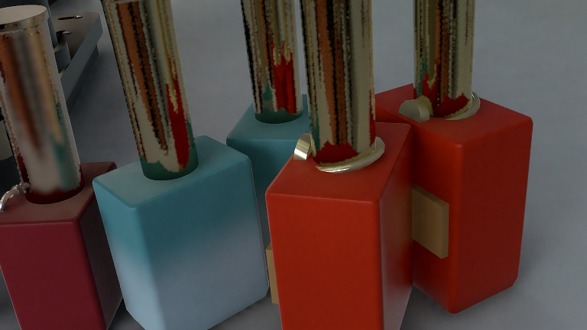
**Question:** How much distance separates the camera from the surface at (285, 145)? Answer in a sentence.
**Answer:** The camera sees the surface at (285, 145) at a depth of 166 millimetres.

**Question:** Estimate depth: the turquoise polish bottle at (179, 279). Answer in a sentence.
**Answer:** In camera coordinates, the turquoise polish bottle at (179, 279) has a depth of 154 millimetres.

**Question:** ok so the surface at (407, 227) and the surface at (307, 18), which one is further away from the camera in this shot
Answer in a sentence.
**Answer:** Between the surface at (407, 227) and the surface at (307, 18), the object deeper in the scene is the surface at (407, 227).

**Question:** Please tell me the depth of the surface at (525, 186) as seen from the camera. Answer in a sentence.
**Answer:** The surface at (525, 186) is at a depth of 157 millimetres.

**Question:** Estimate depth: the surface at (345, 117). Answer in a sentence.
**Answer:** The distance between the lens and the surface at (345, 117) is 131 millimetres.

**Question:** Tell me the distance from the viewpoint to the surface at (438, 289). Answer in a sentence.
**Answer:** The camera is separated from the surface at (438, 289) by 163 millimetres.

**Question:** In this picture, how far from the camera is the surface at (34, 250)? Answer in a sentence.
**Answer:** Along the camera's viewing axis, the surface at (34, 250) is 155 millimetres out.

